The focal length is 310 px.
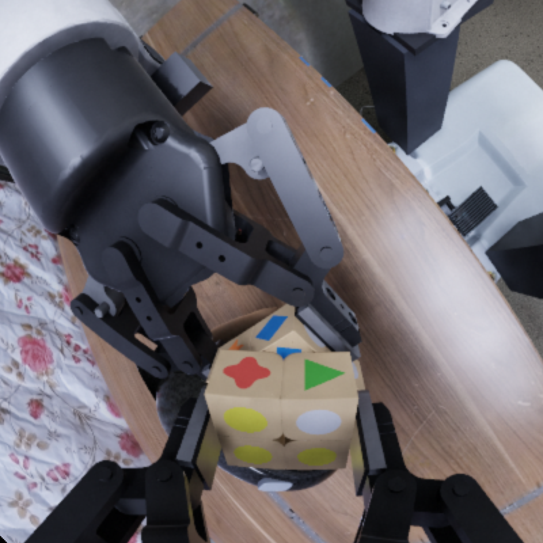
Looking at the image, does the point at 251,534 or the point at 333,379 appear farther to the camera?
the point at 251,534

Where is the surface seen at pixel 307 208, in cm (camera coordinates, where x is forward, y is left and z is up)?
(9.8, -1.2, 2.1)

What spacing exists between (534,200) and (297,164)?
0.912 meters

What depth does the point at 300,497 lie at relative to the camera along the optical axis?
0.425m

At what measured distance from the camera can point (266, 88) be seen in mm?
429

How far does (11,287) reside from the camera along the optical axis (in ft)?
1.730

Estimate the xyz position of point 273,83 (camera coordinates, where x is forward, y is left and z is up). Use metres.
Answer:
(0.424, 0.003, 0.298)

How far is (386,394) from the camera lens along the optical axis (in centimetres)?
36.8

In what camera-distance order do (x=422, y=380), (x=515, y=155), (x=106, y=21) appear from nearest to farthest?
(x=106, y=21)
(x=422, y=380)
(x=515, y=155)

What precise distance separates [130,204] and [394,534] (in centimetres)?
13.3

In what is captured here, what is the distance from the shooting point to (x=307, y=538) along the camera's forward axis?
423mm

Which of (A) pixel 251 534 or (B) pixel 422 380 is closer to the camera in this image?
(B) pixel 422 380

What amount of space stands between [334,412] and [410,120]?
667mm

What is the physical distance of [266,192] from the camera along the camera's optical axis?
1.414 ft

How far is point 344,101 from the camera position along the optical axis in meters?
0.378

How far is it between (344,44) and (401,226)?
1056mm

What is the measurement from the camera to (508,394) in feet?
0.980
